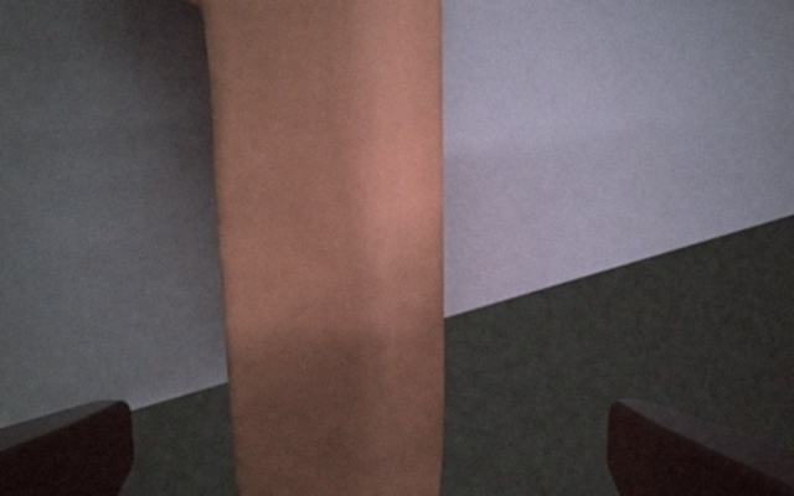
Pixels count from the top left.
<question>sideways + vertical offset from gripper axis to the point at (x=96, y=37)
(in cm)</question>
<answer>left 7.5 cm / up 7.4 cm</answer>
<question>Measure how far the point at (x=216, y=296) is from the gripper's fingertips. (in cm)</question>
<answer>7.8 cm</answer>
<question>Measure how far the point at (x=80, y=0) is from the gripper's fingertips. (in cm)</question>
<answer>13.6 cm</answer>
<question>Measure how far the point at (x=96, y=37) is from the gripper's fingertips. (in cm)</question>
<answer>12.8 cm</answer>
